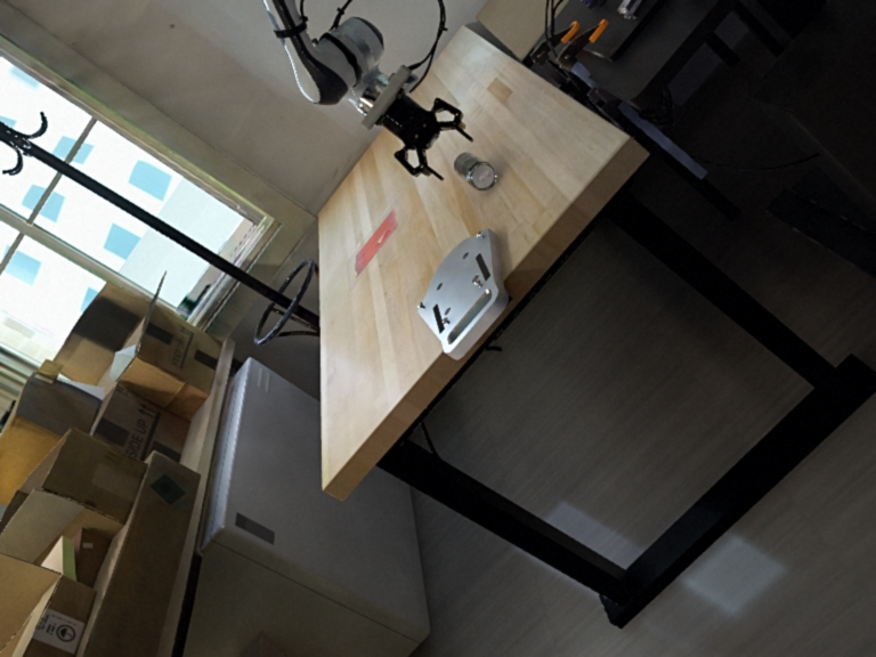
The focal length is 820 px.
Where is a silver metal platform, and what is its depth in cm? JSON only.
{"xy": [473, 283], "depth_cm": 127.6}
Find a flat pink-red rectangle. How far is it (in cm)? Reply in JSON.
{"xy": [390, 230], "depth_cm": 189.2}
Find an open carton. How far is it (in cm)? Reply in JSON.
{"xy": [122, 343], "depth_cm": 282.4}
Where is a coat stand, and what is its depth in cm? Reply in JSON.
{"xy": [27, 147], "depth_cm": 221.5}
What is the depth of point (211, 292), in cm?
283.9
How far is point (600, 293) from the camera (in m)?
2.47
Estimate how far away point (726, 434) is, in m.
1.75
